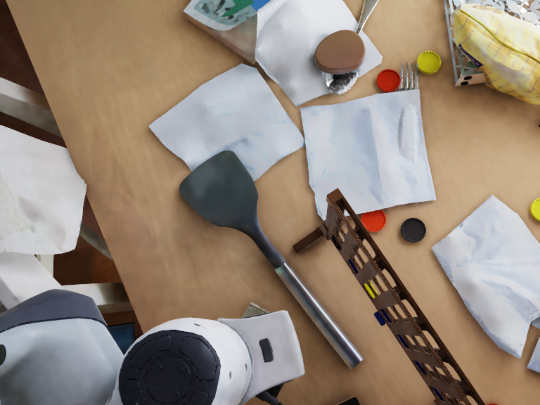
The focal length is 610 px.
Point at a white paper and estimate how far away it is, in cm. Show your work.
Pixel: (234, 119)
Edge pixels: (186, 163), (276, 98)
Apparent span = √((276 − 186)² + (163 − 98)²) = 111 px
Physical span ≈ 15.3 cm
Distance from the camera = focal length × physical span / apparent span = 610 × 15.3 / 111 = 84.1 cm
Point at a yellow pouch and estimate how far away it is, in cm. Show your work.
Pixel: (519, 44)
Edge pixels: (485, 84), (512, 16)
Apparent span = √((512 − 485)² + (84 − 16)²) = 73 px
Physical span ≈ 9.3 cm
Distance from the camera = focal length × physical span / apparent span = 610 × 9.3 / 73 = 77.7 cm
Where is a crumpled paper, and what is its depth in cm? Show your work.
Pixel: (506, 266)
Edge pixels: (462, 222), (536, 318)
Apparent span = √((536 − 462)² + (318 − 222)²) = 121 px
Physical span ≈ 14.8 cm
Distance from the camera = focal length × physical span / apparent span = 610 × 14.8 / 121 = 74.6 cm
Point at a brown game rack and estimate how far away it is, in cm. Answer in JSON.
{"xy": [399, 325], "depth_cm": 64.6}
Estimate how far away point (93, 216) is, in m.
1.60
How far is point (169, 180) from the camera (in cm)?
83.9
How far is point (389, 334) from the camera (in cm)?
77.9
